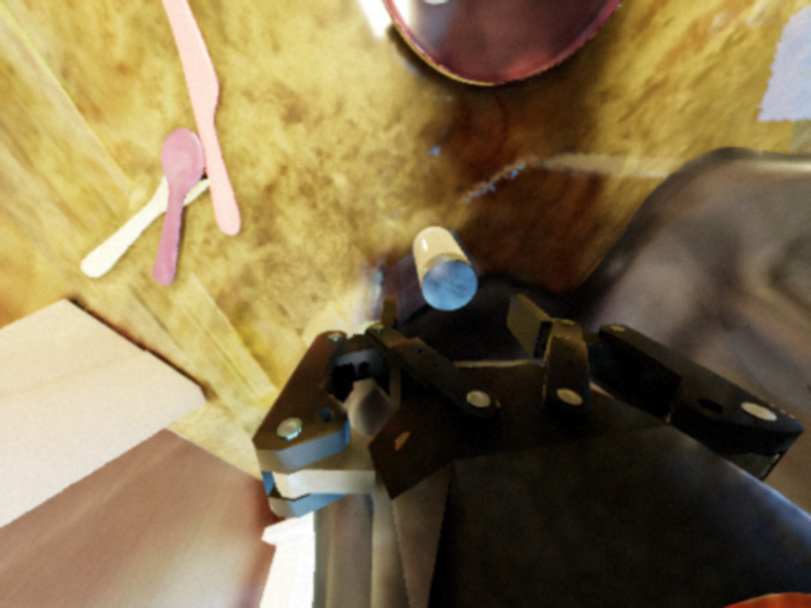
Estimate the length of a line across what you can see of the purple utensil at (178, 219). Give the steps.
True size ≈ 14.8 cm
Edge pixels: (174, 279), (185, 128)
Apparent size = √((185 − 174)² + (279 − 128)²) = 151 px
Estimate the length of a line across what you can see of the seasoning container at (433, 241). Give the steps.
True size ≈ 4.2 cm
Edge pixels: (413, 256), (455, 241)
Apparent size = √((455 − 413)² + (256 − 241)²) = 45 px
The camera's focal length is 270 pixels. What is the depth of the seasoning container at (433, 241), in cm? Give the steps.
Distance = focal length × true size / apparent size = 270 × 4.2 / 45 = 25.2 cm
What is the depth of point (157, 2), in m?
0.185
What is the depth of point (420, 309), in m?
0.319
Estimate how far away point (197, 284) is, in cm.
29.2
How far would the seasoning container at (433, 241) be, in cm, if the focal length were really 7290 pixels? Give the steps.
Distance = focal length × true size / apparent size = 7290 × 4.2 / 45 = 680.4 cm
